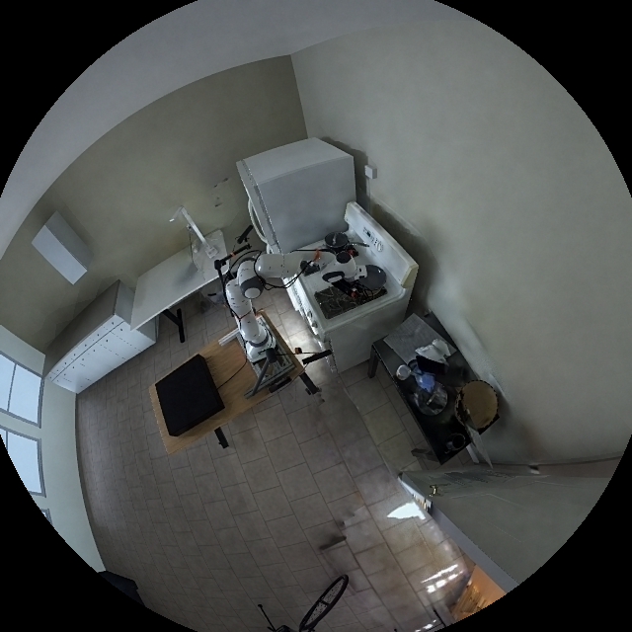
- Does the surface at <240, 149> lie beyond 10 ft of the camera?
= no
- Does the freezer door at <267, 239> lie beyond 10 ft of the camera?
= no
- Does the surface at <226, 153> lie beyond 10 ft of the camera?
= no
